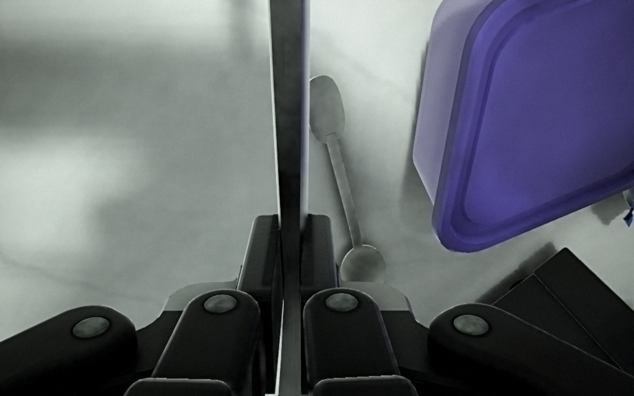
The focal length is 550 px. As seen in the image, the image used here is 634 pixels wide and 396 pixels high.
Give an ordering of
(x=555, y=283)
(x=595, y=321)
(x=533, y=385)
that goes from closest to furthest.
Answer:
(x=533, y=385), (x=595, y=321), (x=555, y=283)

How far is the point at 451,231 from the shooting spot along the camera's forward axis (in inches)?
12.69

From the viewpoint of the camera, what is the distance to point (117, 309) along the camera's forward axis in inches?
14.54

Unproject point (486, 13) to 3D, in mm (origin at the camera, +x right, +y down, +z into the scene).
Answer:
(78, -85, 252)

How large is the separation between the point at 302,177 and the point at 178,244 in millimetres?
265

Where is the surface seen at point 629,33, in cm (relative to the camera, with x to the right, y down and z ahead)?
(16.2, -8.5, 28.3)

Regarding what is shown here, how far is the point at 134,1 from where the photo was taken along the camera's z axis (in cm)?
26.4

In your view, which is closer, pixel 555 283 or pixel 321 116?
pixel 321 116

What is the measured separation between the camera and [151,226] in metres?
0.340

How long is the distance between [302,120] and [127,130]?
0.223m

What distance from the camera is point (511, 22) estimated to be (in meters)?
0.259

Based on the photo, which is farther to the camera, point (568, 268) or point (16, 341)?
point (568, 268)

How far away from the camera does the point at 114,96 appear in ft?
0.942

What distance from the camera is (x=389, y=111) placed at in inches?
13.66

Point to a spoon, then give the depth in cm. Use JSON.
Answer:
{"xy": [329, 106], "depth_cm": 32.9}

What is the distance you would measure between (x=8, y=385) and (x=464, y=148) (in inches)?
9.98

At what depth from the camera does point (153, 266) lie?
14.09 inches

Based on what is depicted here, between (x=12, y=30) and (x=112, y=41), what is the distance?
0.043 m
